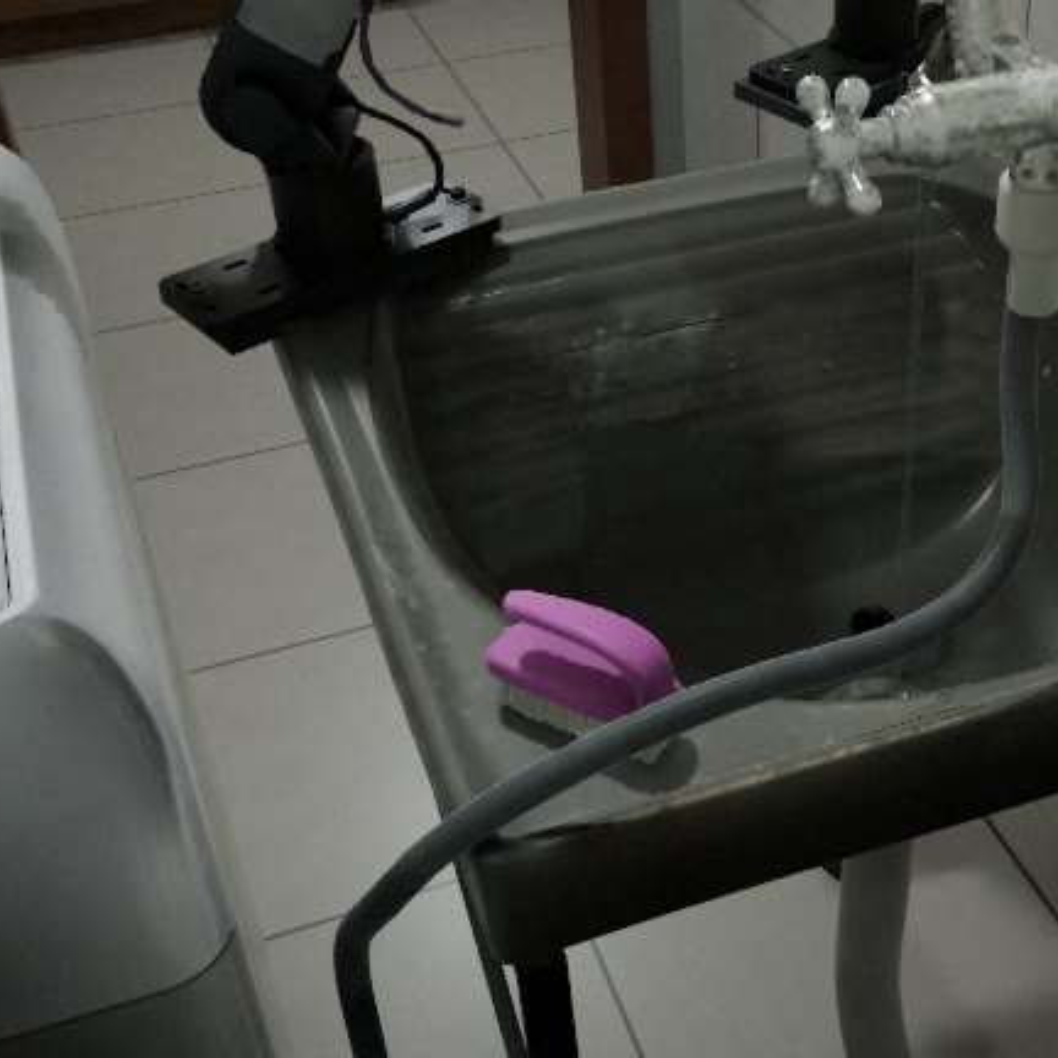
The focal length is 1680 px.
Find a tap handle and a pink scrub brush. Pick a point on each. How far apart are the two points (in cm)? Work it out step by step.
Tap handle: pixel (841, 126), depth ~ 56.2 cm
Pink scrub brush: pixel (571, 657), depth ~ 69.0 cm
Gap across the image ~ 21.4 cm
Depth gap = 69.0 - 56.2 = 12.8 cm
Total distance = sqrt(gap across the image**2 + depth gap**2) = sqrt(21.4**2 + 12.8**2) = 24.9 cm
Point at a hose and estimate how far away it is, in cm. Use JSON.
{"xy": [569, 760], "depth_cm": 60.9}
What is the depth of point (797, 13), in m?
1.942
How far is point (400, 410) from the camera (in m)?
0.963
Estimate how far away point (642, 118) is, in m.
2.366
